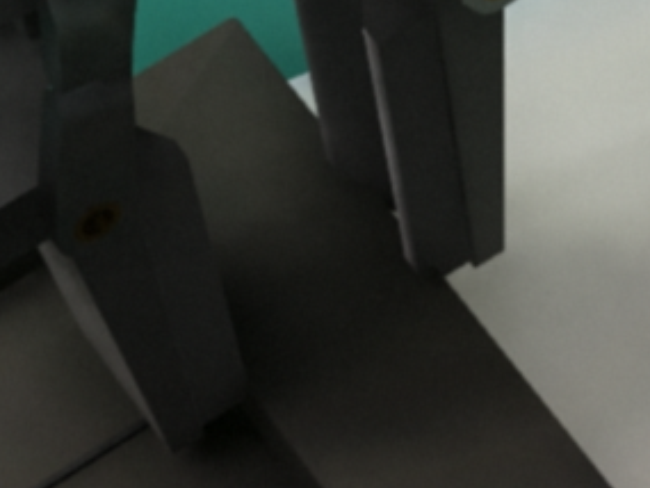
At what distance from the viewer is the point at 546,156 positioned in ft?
1.659

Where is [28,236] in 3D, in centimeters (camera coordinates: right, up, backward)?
(-3.2, 0.1, -40.9)

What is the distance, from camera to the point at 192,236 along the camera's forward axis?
0.431m

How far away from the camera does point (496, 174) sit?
0.458 meters

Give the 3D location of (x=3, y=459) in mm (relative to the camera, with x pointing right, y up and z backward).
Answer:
(-40, -27, -470)

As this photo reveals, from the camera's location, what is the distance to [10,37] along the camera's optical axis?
16.28 inches

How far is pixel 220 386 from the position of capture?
0.459 metres

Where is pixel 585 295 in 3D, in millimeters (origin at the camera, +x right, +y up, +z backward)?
(34, -7, -494)

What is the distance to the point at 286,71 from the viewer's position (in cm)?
53.4

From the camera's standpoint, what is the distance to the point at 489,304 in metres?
0.495

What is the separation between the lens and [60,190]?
39.8 centimetres

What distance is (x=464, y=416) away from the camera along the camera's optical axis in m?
0.456
